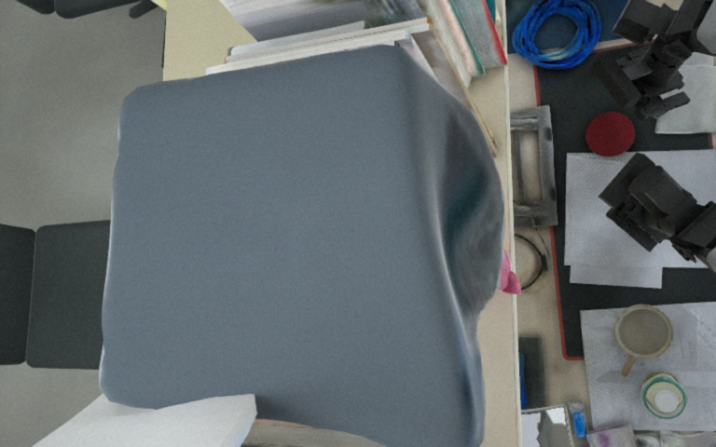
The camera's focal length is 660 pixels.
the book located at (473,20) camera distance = 0.73 m
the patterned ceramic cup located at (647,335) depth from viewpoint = 1.15 m
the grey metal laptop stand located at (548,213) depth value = 1.25 m
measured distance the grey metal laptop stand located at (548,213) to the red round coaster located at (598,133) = 0.18 m
